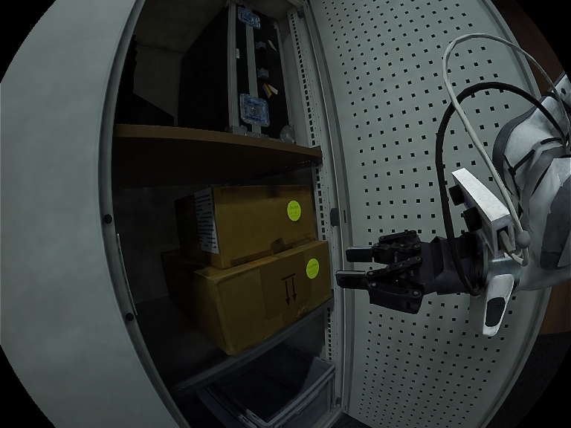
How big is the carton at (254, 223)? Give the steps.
Real span ~ 44.9 cm
Endpoints: (177, 232), (313, 217)
Span in the image = sqrt((313 - 177)**2 + (232 - 217)**2) = 137 px
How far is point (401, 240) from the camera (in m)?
0.27
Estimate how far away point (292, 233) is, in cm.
64.4
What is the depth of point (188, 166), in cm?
57.3
